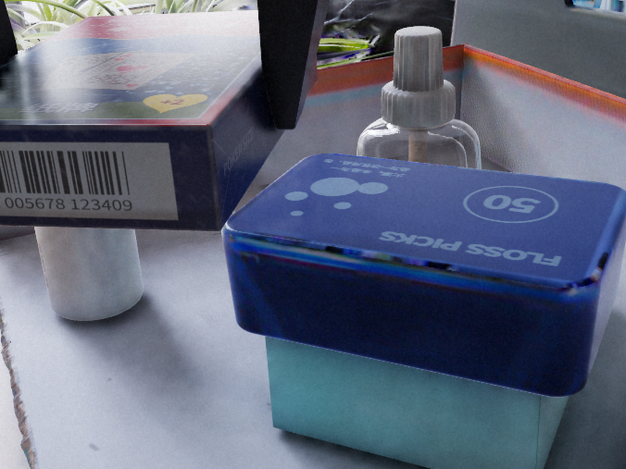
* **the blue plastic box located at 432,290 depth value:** 199 millimetres
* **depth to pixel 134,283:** 305 millimetres
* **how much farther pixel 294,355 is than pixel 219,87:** 73 millimetres
